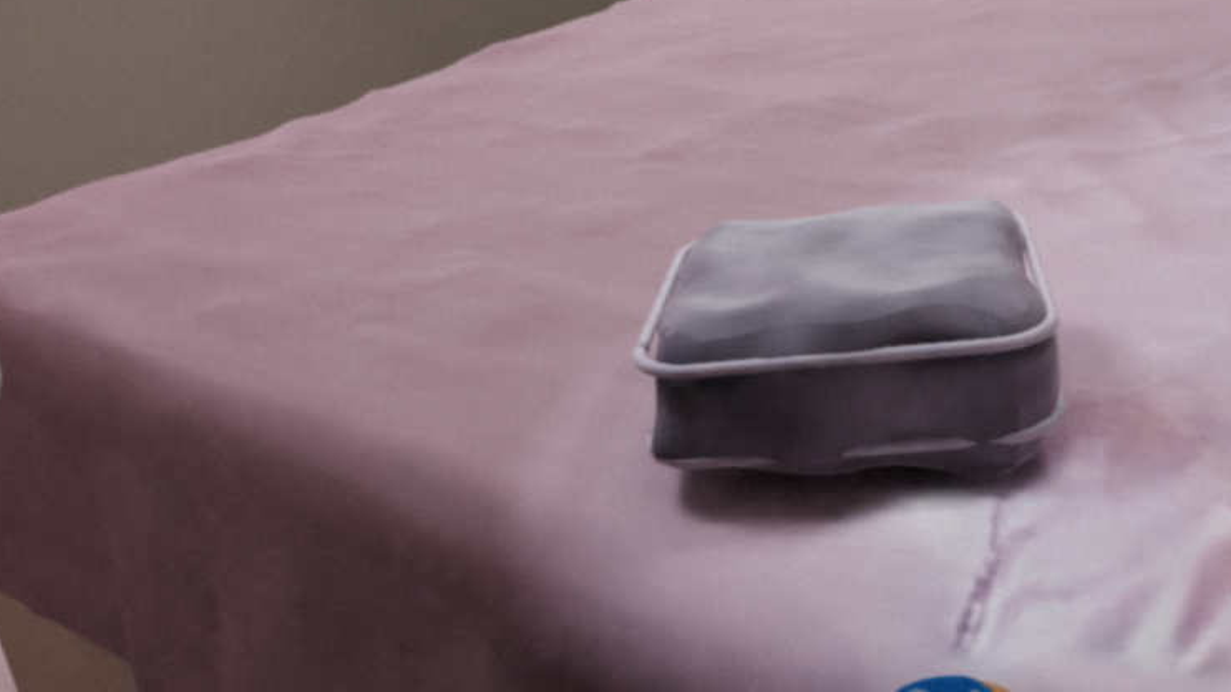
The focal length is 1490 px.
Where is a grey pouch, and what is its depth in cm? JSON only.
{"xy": [949, 304], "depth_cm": 60.0}
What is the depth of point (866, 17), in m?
1.52
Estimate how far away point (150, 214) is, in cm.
121.3
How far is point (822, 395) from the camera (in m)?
0.60
